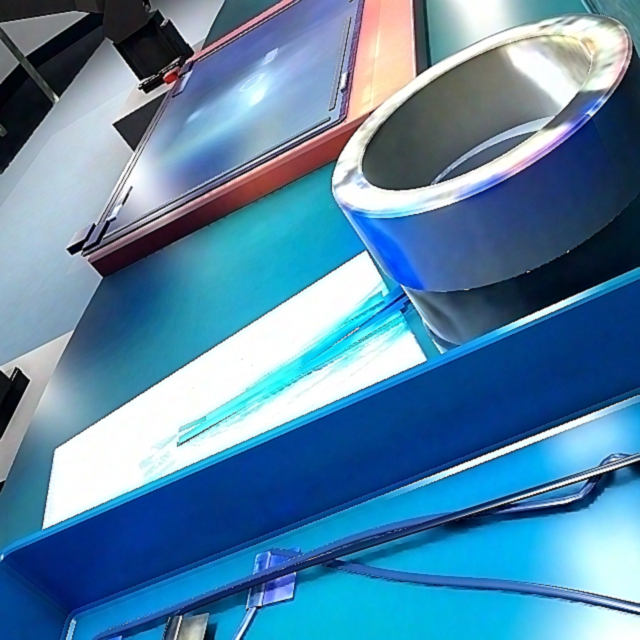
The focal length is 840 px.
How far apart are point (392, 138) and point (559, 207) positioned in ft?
0.31

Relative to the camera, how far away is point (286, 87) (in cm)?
65.6

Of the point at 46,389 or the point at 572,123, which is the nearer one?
the point at 572,123

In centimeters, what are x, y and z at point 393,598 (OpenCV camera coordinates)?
(2.3, 8.8, 26.7)

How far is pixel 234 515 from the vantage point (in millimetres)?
312

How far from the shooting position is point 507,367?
0.27 meters

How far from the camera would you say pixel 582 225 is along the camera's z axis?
257mm

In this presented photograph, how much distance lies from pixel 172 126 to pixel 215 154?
5.75 inches

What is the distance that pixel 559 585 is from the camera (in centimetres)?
23.8

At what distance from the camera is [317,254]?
47.3 centimetres

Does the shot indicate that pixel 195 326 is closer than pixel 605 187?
No

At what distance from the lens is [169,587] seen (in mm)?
329

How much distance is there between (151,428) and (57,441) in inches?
3.21

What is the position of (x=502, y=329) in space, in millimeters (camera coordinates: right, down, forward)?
(57, 3, 265)

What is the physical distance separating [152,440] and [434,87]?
219 mm

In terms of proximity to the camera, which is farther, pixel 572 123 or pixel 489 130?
pixel 489 130

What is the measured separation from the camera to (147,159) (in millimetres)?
724
